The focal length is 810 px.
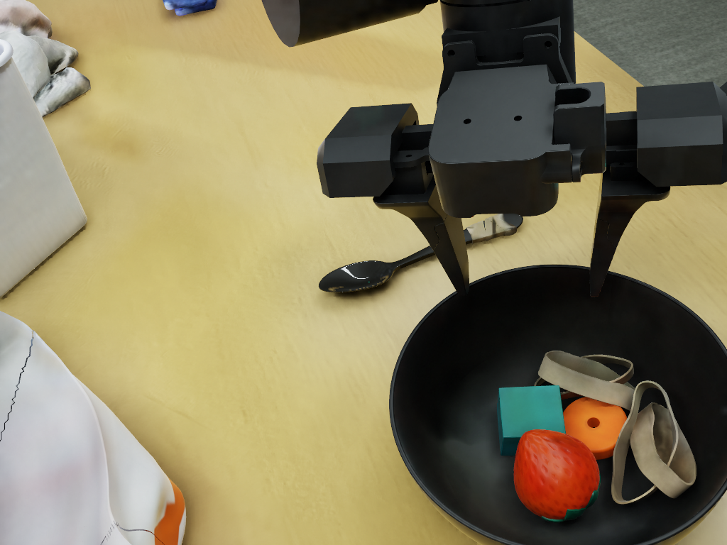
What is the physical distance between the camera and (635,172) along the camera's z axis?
1.195ft

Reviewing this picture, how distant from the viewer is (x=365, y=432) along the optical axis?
19.07 inches

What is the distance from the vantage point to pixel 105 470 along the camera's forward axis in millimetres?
428

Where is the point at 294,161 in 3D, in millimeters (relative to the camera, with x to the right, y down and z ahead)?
(-58, -94, 682)

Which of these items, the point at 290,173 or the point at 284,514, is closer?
the point at 284,514

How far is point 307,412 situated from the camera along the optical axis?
1.645 feet

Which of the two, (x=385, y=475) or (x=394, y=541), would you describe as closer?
(x=394, y=541)

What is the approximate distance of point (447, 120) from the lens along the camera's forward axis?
32.6 cm

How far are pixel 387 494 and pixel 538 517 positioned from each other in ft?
0.274

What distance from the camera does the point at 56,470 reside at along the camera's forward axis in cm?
46.7

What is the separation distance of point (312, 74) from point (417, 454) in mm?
458

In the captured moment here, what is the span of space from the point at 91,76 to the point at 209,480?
1.714 feet

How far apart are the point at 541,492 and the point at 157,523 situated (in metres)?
0.198

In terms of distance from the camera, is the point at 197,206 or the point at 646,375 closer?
the point at 646,375

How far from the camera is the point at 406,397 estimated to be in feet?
1.430

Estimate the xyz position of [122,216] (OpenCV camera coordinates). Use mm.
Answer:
(-199, -46, 668)

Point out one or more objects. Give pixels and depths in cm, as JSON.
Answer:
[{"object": "rubber band", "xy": [593, 383], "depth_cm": 45.2}, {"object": "spoon", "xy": [339, 277], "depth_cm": 57.0}]

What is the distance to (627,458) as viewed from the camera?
1.447 ft
